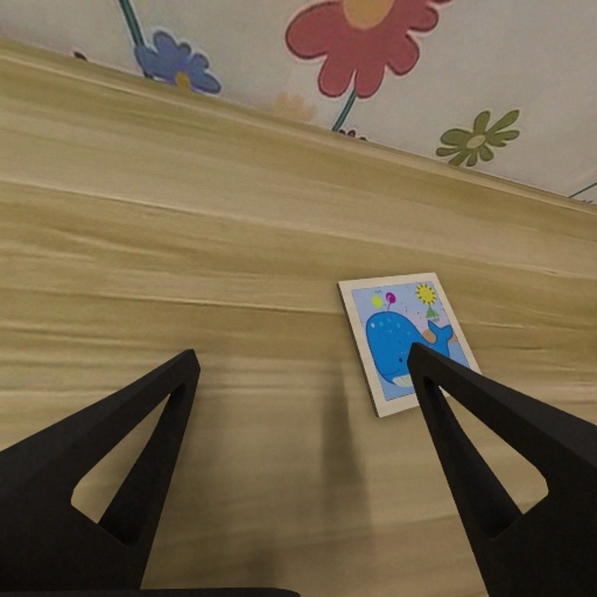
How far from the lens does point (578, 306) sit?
288 mm

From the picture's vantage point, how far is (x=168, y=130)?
0.228 metres

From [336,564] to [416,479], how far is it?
0.072m

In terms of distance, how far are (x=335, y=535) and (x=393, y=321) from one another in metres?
0.149

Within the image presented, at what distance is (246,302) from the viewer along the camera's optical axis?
0.182m

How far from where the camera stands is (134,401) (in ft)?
0.233

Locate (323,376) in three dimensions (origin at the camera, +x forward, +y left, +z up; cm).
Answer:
(17.6, -1.9, -5.8)

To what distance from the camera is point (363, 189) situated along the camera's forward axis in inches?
10.58

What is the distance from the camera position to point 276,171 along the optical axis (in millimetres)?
244

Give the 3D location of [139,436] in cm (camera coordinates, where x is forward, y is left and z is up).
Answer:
(13.5, 9.1, -7.9)

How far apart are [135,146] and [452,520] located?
1.259 ft

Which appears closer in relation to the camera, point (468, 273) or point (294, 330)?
point (294, 330)

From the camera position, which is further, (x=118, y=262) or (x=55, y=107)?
(x=55, y=107)

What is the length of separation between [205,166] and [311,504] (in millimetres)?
279

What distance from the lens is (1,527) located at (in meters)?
0.041

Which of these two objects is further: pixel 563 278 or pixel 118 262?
pixel 563 278

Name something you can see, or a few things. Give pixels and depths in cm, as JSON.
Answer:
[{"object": "wooden puzzle board", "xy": [367, 370], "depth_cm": 18.0}]

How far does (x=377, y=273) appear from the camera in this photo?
0.227 m
